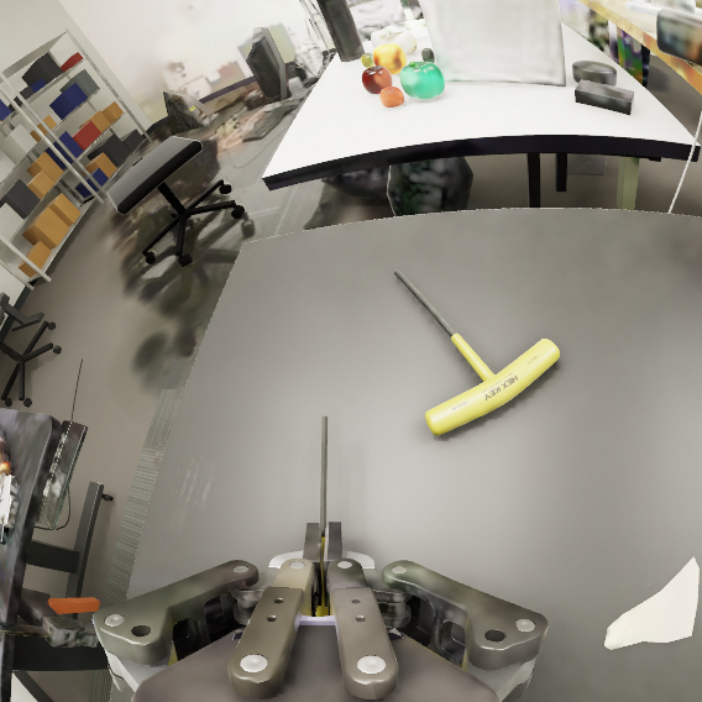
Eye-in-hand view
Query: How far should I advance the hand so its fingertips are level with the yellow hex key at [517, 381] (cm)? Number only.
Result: 1.1
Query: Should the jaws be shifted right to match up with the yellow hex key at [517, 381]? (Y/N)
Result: Y
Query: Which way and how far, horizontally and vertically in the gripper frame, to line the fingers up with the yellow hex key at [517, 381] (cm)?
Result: 9.4 to the right, 7.4 up
